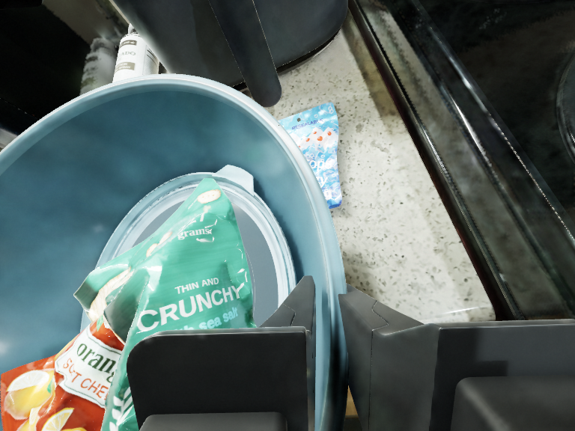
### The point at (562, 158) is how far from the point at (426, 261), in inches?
~4 in

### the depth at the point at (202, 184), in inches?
I'd say 8 in.

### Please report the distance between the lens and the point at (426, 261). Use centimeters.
19 cm or so.

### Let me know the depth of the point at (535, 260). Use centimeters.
The camera is 13 cm from the point at (535, 260).

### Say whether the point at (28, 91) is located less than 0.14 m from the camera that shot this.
No

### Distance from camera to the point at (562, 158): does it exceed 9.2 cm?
Yes

